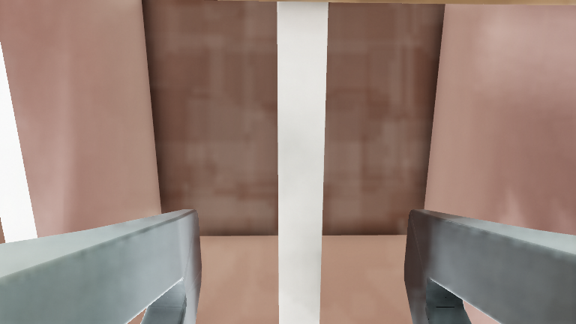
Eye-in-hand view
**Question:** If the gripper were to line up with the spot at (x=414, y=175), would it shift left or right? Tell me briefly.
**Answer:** Right for the spot at (x=414, y=175).

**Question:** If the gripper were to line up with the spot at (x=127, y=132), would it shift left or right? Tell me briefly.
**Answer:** Left for the spot at (x=127, y=132).

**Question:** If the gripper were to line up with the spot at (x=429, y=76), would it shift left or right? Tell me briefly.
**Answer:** Right for the spot at (x=429, y=76).

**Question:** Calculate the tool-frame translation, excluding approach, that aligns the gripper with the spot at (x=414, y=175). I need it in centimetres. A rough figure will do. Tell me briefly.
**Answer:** It's 4 centimetres right and 2 centimetres down.

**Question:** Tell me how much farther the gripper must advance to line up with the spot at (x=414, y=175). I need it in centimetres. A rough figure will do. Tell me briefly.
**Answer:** 8 centimetres along the approach axis.

